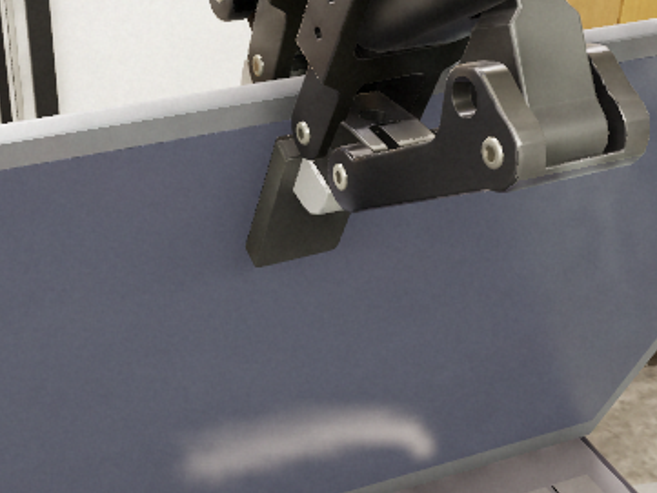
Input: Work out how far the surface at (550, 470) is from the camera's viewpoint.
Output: 47.6 centimeters
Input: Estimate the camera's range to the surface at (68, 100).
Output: 142.2 centimeters
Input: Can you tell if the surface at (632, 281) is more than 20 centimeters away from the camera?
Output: Yes
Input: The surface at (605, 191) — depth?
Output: 32.8 centimeters
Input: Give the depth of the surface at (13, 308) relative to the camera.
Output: 26.0 centimeters
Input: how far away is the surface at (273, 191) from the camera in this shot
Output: 25.2 centimeters
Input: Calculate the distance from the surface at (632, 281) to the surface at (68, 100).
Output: 113.3 centimeters
